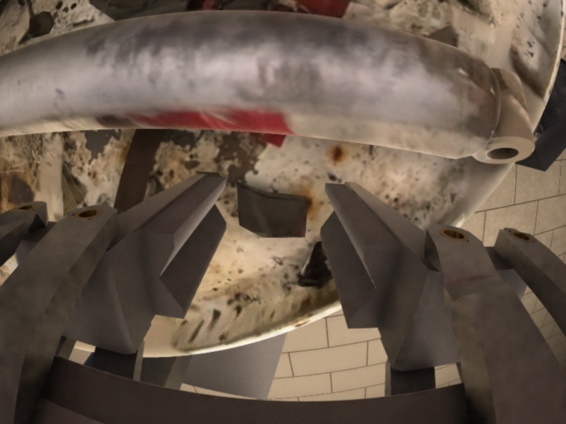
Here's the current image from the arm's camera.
- What's the real length of the dark grey offcut located at [286, 216], longest dimension?
- 28 millimeters.
- quick check: the dark grey offcut located at [286, 216] or the silver shock absorber located at [384, 82] closer to cam?
- The silver shock absorber.
- For a 43 millimeters opening, is the dark grey offcut located at [286, 216] narrow enough? True or false?
- True.
